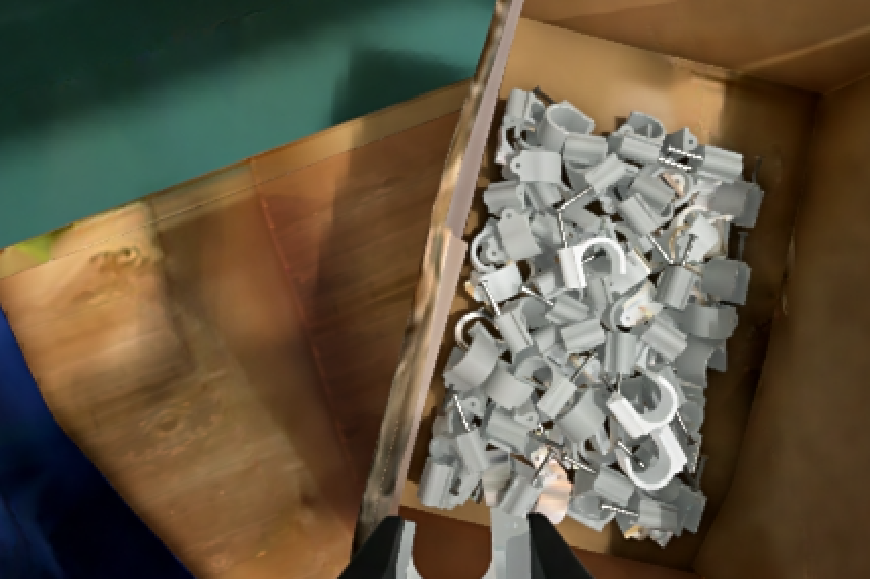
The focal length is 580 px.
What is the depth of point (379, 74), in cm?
37.3
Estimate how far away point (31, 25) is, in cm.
36.6
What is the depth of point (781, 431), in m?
0.22
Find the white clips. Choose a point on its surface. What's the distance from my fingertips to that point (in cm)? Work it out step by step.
Where the fingertips would meet: at (465, 544), depth ≈ 10.1 cm
White clips: at (688, 287), depth ≈ 22.7 cm
Forward = object depth − fingertip depth = 22.7 − 10.1 = 12.6 cm
Right of the fingertips ≈ 8.7 cm
Down from the fingertips ≈ -3.5 cm
Straight-line distance = √(forward² + right² + down²) = √(12.6² + 8.7² + (-3.5)²) = 15.7 cm
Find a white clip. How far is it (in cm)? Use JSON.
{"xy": [631, 419], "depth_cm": 21.1}
